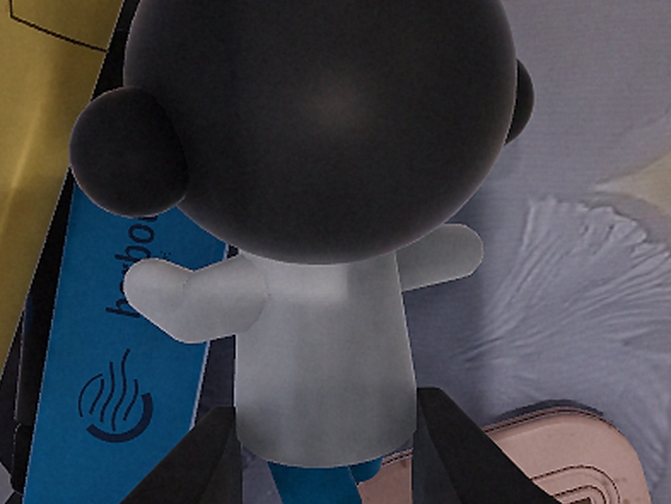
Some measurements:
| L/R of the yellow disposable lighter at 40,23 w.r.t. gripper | left |
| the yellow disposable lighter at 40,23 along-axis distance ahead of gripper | 4 centimetres |
